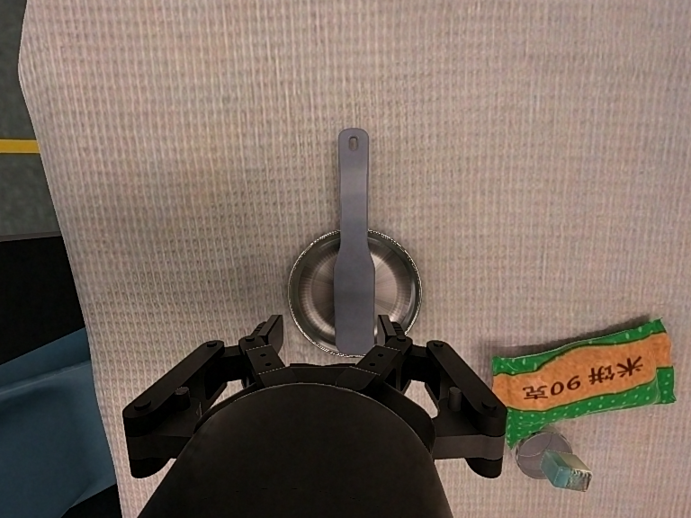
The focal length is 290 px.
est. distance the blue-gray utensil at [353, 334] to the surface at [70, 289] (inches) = 17
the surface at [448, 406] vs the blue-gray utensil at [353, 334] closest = surface at [448, 406]
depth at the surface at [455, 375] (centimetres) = 12
